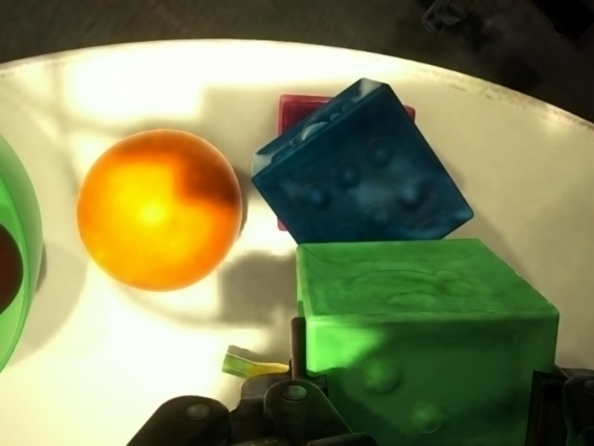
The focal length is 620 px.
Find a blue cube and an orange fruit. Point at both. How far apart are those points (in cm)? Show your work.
Blue cube: at (332, 165), depth: about 20.3 cm
Orange fruit: at (162, 187), depth: about 24.1 cm
Gap in the image plane: about 6.4 cm
Depth gap = 24.1 - 20.3 = 3.8 cm
Total distance = sqrt(gap in the image plane^2 + depth gap^2) = sqrt(6.4^2 + 3.8^2) = 7.4 cm
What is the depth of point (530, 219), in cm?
32.1
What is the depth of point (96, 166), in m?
0.25
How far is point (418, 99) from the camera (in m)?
0.30
